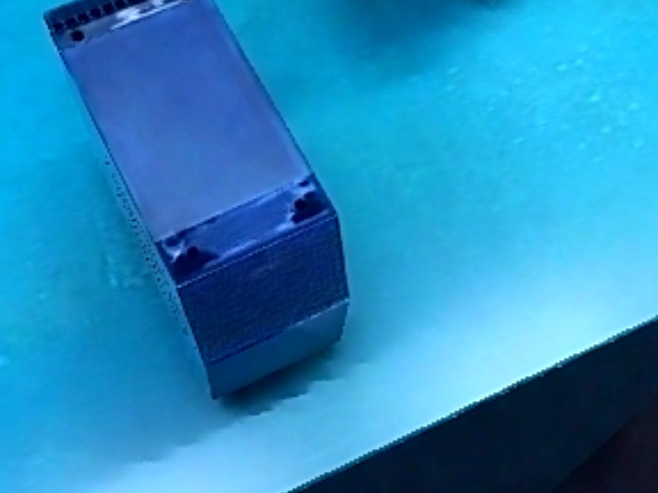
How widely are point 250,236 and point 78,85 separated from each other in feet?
0.300

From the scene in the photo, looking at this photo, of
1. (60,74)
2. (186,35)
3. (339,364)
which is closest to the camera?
(186,35)

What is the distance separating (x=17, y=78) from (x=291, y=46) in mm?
133

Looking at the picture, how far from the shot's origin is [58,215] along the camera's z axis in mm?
534

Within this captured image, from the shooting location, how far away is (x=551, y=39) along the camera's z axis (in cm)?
57.6

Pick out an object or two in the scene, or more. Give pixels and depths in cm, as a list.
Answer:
- dark case [183,144]: 42.0 cm

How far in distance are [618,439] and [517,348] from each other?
199 millimetres

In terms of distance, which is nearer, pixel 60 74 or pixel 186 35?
pixel 186 35

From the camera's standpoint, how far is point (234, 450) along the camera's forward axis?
1.620ft

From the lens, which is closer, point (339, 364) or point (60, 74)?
point (339, 364)

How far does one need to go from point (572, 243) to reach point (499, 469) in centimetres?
72.6

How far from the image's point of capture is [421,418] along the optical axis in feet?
1.643

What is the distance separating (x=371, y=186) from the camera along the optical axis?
54.3 cm

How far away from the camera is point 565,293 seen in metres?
0.524

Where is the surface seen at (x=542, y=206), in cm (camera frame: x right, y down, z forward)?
(10.1, -1.9, 54.1)

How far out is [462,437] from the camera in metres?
1.228

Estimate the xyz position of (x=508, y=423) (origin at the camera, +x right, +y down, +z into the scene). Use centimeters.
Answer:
(19.4, 19.1, 123.5)

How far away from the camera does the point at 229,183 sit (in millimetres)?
412
